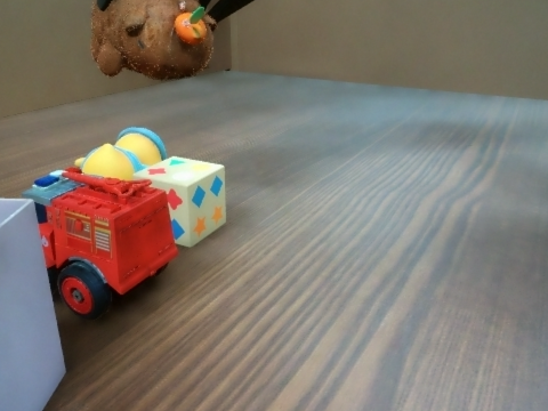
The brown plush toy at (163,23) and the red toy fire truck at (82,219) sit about 6 in from each other.
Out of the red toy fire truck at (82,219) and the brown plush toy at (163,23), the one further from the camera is the brown plush toy.
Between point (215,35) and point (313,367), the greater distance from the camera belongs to point (215,35).
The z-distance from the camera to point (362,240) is 15 in.
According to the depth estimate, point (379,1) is 38 in from the camera.
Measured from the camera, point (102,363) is 10 in away.
